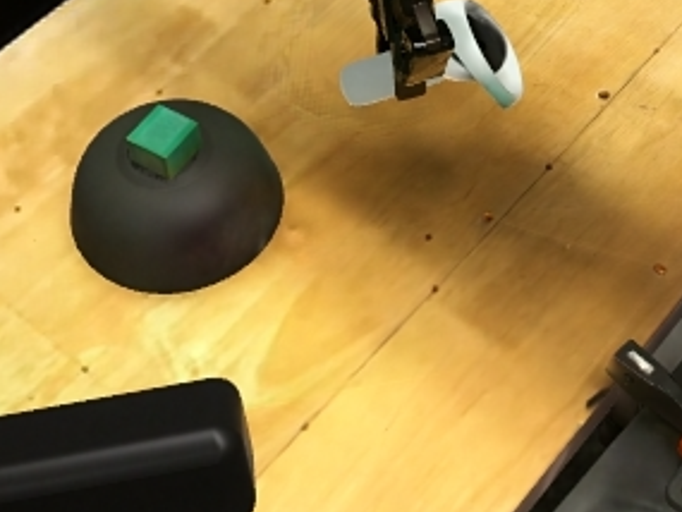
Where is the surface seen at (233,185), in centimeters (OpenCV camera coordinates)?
(-7.9, -5.2, 91.7)

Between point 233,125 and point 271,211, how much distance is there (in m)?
0.072

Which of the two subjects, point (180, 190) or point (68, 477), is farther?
point (180, 190)

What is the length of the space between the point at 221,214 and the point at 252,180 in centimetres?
3.8

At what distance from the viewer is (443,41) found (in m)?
0.777

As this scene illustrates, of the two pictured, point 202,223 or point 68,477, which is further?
point 202,223

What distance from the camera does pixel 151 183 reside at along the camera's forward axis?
90.7 centimetres

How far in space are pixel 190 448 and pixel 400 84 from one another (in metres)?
0.585

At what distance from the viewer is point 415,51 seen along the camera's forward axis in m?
0.775

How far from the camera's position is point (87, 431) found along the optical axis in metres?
0.317

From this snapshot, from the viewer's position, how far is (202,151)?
92.1cm

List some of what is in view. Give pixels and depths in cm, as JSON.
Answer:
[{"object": "dark bowl", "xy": [199, 230], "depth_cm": 90.5}, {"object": "green block", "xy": [151, 144], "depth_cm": 89.3}]

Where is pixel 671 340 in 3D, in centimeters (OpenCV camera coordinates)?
(34.1, 8.6, 132.8)

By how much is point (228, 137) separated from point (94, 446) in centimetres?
64.0

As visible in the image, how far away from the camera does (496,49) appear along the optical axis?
89.8 centimetres

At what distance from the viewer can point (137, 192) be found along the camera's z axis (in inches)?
35.71

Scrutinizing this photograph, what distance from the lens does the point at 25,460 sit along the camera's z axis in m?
0.310
